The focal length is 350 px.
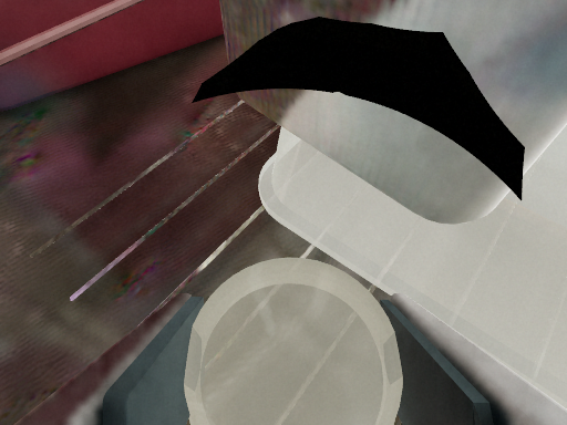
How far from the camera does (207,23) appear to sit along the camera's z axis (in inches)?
9.90

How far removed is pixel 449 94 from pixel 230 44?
0.093m

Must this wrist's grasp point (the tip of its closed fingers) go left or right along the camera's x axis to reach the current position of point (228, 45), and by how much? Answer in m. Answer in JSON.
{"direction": "left", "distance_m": 0.017}

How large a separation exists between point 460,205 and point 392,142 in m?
0.020

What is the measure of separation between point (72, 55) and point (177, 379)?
0.226 metres

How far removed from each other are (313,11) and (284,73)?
0.063 meters

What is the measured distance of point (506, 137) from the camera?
0.015m

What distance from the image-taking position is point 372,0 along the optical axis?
60 millimetres

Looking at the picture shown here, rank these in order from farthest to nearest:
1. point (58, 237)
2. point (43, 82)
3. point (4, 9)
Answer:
point (43, 82) > point (4, 9) > point (58, 237)

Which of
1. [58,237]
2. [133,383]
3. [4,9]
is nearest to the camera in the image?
[133,383]

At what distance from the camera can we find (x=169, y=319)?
7.0 cm

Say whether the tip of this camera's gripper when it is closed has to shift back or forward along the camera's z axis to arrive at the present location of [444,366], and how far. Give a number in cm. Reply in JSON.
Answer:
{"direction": "back", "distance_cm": 3.4}

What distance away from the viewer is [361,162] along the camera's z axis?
0.087m

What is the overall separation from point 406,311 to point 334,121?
47 millimetres

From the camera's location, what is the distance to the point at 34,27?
194 millimetres

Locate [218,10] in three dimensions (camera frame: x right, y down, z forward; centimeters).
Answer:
(-4.7, -14.5, 25.0)

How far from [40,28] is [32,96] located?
0.043 m

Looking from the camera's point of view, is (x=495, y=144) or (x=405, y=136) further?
(x=405, y=136)

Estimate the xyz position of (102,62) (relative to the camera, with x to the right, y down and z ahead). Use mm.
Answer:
(-118, -98, 227)

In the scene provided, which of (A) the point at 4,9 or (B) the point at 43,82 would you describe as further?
(B) the point at 43,82

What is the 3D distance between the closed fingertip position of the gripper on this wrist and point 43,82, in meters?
0.227

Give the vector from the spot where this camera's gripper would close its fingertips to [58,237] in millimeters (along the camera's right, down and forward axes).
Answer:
(-98, -21, 61)

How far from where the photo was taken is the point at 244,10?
84mm

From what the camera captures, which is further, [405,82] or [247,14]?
[247,14]

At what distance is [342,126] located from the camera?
8.4cm

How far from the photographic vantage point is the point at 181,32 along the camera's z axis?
0.244 meters

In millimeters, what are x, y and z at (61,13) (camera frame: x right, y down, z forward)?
(-126, -113, 197)
